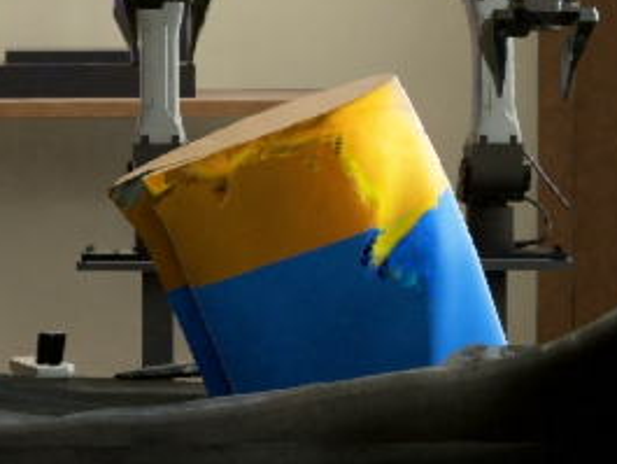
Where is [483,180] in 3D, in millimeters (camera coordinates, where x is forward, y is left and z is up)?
(4909, -223, 65)

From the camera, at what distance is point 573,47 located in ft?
15.270

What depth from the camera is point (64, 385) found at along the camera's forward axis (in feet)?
15.176

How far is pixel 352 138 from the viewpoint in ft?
14.317

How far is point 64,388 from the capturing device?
4591 millimetres

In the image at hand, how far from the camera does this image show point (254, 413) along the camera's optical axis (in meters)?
4.115

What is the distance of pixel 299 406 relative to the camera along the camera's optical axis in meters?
4.113

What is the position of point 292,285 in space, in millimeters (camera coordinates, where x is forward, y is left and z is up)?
(4374, 19, -61)

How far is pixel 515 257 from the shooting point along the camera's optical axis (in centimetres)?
493.4

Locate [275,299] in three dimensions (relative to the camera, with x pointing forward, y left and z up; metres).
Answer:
(4.377, 0.037, -0.077)

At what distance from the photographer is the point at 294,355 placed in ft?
14.407

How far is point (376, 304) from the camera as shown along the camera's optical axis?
4.379 m
